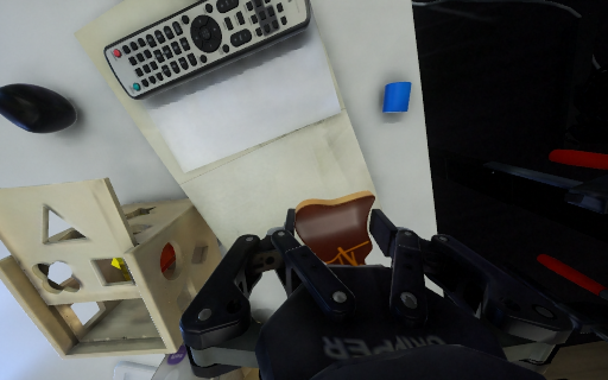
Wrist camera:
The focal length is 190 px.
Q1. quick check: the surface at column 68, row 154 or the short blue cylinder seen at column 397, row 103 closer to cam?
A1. The short blue cylinder seen at column 397, row 103.

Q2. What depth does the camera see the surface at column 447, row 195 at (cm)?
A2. About 112 centimeters.

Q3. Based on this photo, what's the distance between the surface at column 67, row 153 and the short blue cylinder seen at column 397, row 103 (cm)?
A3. About 47 centimeters.

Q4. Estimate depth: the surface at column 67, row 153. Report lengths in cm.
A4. About 29 centimeters.

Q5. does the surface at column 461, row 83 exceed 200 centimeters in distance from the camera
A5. No.

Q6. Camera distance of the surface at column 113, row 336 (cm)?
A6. About 24 centimeters.

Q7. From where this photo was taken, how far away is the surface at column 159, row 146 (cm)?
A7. About 25 centimeters.

